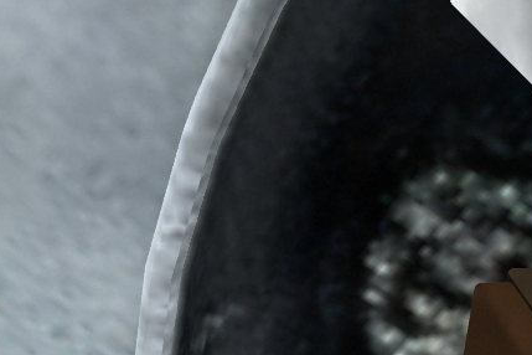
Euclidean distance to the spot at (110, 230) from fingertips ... 28 millimetres
